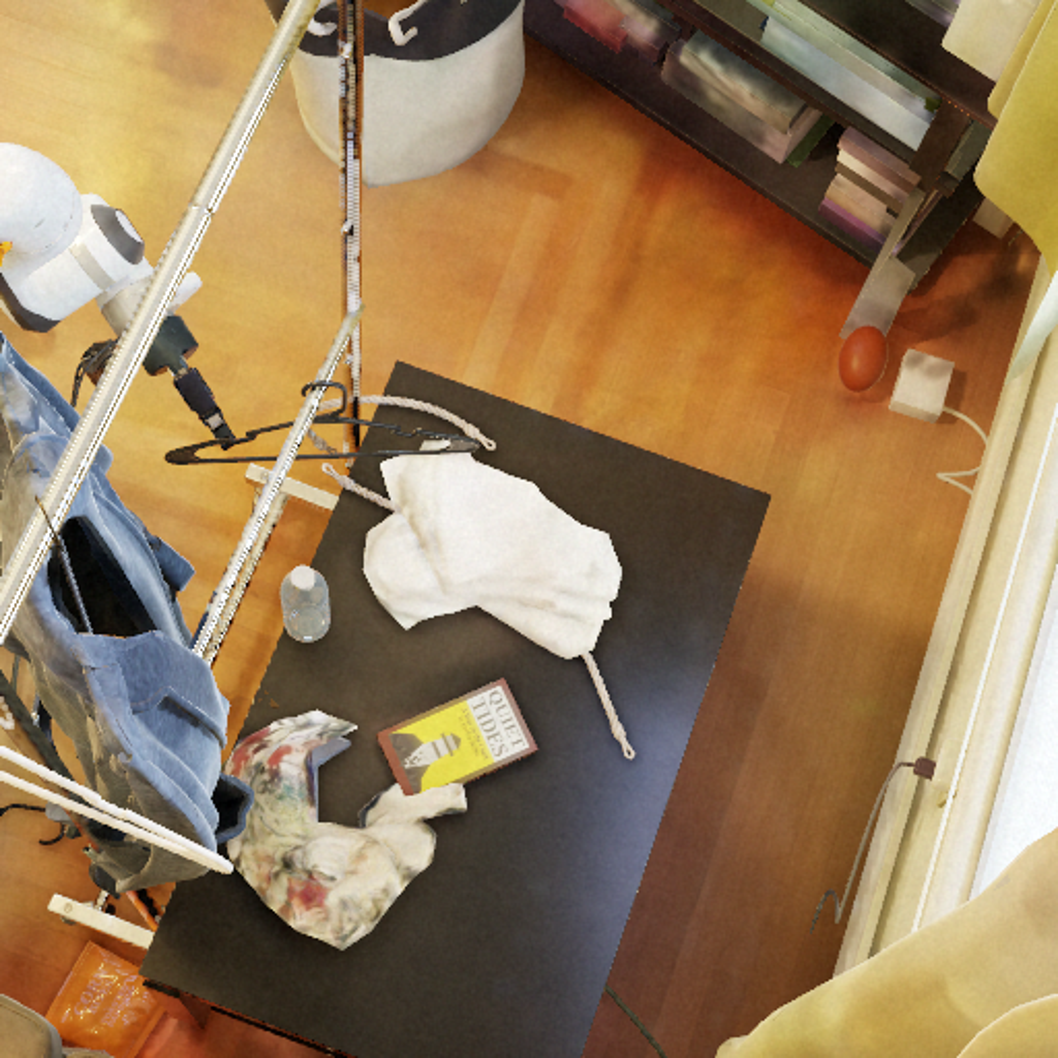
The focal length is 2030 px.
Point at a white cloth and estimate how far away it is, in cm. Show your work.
Pixel: (430, 544)
Edges: (370, 529), (621, 574)
Apparent size = √((621 - 370)² + (574 - 529)²) = 255 px
Actual size ≈ 34.1 cm
Depth = focal length × actual size / apparent size = 2030 × 34.1 / 255 = 271.5 cm
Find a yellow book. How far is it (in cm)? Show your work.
Pixel: (428, 755)
Edges: (390, 772), (521, 715)
Apparent size = √((521 - 390)² + (772 - 715)²) = 143 px
Actual size ≈ 18.7 cm
Depth = focal length × actual size / apparent size = 2030 × 18.7 / 143 = 265.5 cm
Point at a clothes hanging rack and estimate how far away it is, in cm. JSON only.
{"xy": [118, 383], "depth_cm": 151.3}
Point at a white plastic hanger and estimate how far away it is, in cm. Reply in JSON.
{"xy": [189, 852], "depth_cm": 160.0}
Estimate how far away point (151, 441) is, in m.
3.249
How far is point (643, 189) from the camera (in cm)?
346.4
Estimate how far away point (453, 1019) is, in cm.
254.2
